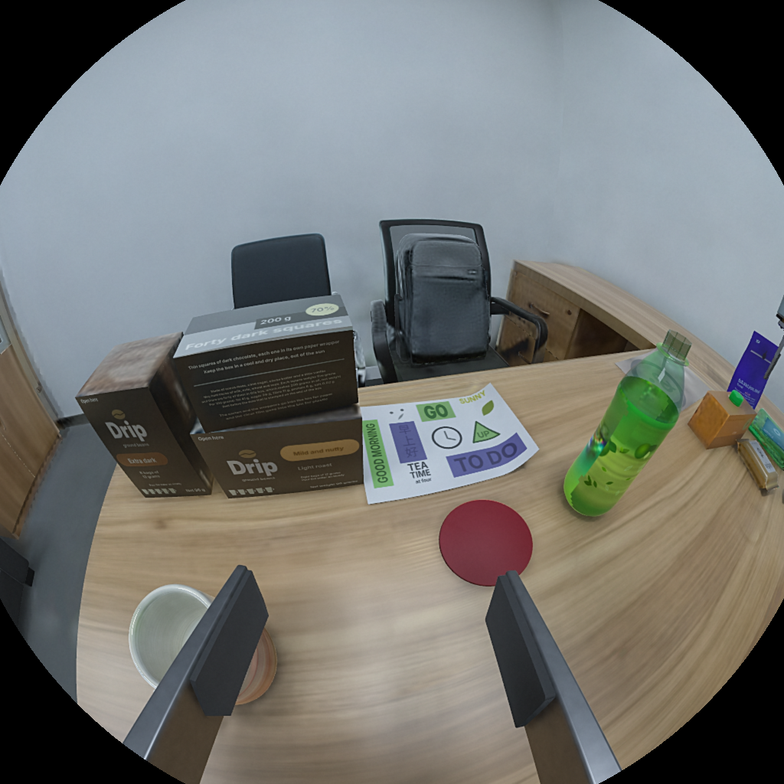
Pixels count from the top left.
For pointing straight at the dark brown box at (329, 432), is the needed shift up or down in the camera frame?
up
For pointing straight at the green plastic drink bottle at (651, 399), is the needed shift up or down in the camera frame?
up
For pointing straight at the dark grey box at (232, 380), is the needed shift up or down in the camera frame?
up
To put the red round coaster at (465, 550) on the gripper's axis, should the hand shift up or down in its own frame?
down
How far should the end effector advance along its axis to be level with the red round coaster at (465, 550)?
about 5.0 inches
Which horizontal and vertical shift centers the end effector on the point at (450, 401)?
3.3 inches to the right and 0.2 inches up
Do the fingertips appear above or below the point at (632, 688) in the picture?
above
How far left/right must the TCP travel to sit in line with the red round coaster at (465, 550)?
2.8 inches to the right
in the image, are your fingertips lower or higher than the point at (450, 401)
lower
